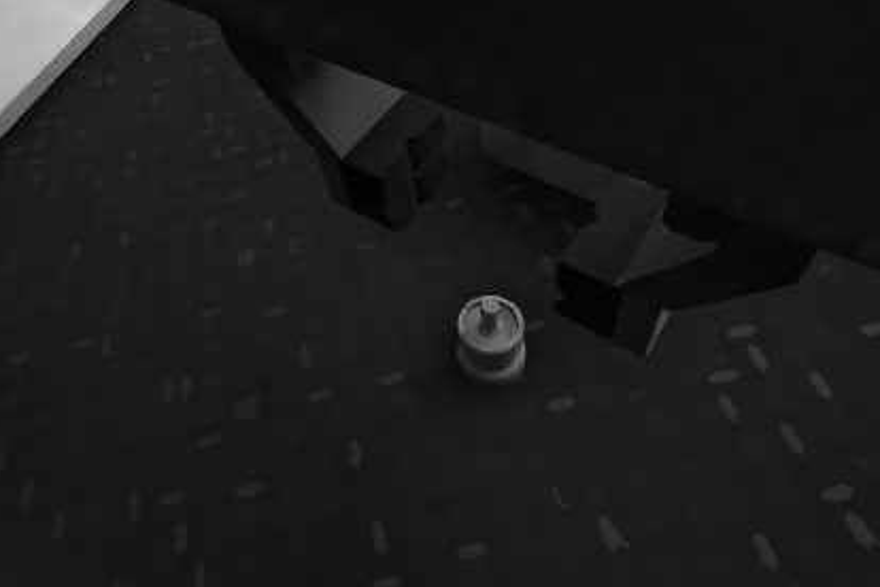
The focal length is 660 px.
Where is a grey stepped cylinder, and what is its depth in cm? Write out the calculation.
Pixel: (494, 347)
Endpoints: (459, 341), (522, 341)
Size in the image = 522 - 459 = 63 px
Real size ≈ 1.3 cm
Distance from the camera = focal length * real size / size in the image = 660 * 1.3 / 63 = 13.6 cm
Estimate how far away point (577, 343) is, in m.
0.145
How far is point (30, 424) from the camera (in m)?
0.156
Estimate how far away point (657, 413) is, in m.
0.133
